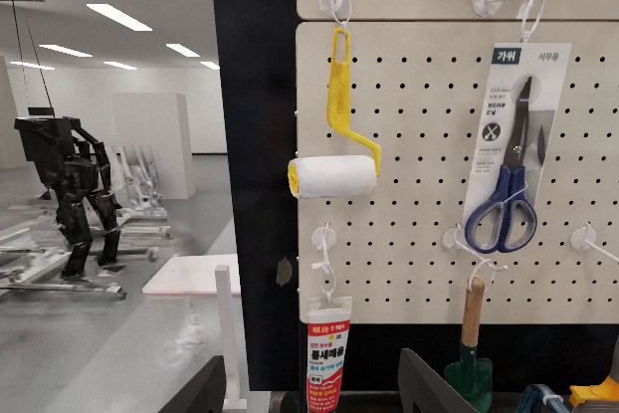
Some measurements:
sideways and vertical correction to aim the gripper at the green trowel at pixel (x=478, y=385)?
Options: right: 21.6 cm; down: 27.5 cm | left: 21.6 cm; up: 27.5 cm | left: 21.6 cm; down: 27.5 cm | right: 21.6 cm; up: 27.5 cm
right: 21.6 cm; down: 27.5 cm
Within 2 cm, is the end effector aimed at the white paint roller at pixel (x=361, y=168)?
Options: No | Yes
No
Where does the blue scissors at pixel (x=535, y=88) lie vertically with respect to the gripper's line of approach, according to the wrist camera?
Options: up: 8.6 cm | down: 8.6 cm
up: 8.6 cm
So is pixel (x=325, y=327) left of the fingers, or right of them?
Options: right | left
right
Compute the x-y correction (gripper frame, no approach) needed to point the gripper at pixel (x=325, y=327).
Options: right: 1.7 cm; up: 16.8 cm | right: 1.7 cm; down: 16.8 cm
right: 1.7 cm; down: 16.8 cm
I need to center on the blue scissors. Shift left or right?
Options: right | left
right
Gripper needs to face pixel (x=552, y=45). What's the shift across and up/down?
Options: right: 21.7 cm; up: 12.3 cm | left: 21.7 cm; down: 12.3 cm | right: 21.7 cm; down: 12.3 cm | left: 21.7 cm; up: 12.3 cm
right: 21.7 cm; up: 12.3 cm
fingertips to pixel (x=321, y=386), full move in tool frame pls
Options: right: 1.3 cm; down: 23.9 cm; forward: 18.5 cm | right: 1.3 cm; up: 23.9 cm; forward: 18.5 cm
right: 1.3 cm; down: 23.9 cm; forward: 18.5 cm
